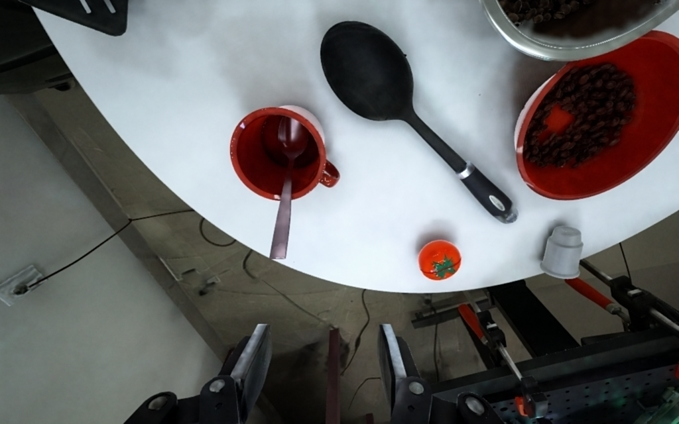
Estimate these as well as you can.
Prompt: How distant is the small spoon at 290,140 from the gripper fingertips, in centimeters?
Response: 21.9 cm

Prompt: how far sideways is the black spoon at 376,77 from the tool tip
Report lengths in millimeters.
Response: right by 50 mm

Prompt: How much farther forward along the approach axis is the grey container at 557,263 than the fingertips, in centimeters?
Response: 21.3 cm

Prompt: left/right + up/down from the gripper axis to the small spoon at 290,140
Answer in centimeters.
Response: left by 4.9 cm and up by 12.3 cm

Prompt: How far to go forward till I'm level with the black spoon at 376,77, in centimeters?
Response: 17.2 cm

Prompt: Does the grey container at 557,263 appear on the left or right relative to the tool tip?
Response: right

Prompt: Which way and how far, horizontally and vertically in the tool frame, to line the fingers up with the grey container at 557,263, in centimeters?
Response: right by 32.4 cm and down by 4.6 cm

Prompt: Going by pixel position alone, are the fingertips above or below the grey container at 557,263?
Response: below

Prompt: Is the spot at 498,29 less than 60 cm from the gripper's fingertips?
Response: yes

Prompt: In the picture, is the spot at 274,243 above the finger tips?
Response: yes

